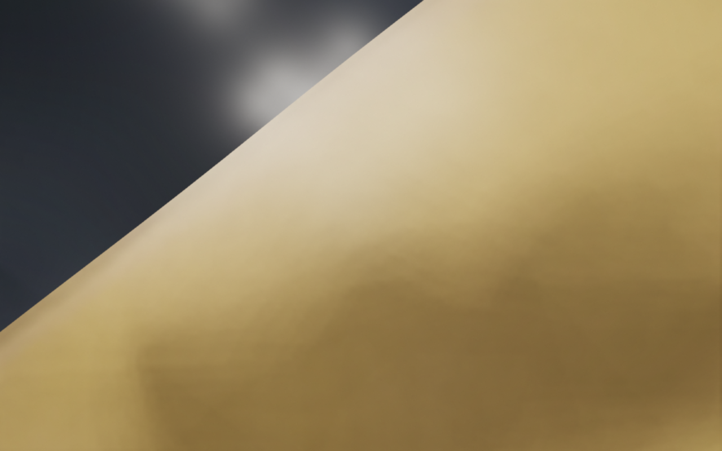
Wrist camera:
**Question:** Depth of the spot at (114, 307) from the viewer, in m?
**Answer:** around 0.124 m

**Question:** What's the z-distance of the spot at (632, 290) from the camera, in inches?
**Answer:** around 4.9 in

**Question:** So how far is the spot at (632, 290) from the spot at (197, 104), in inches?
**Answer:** around 50.0 in

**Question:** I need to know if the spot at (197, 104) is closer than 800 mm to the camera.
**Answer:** no

